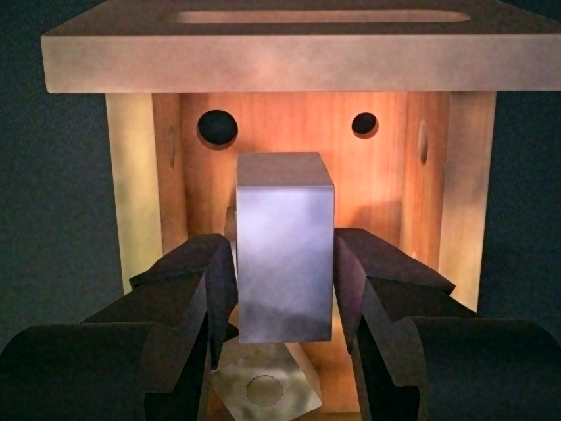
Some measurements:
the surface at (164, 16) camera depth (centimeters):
19.7
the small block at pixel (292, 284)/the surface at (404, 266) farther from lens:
small block at pixel (292, 284)
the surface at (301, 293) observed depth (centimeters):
16.6
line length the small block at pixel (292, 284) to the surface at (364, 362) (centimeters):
2.7
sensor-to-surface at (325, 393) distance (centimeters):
34.4
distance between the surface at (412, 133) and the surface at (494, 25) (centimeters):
11.0
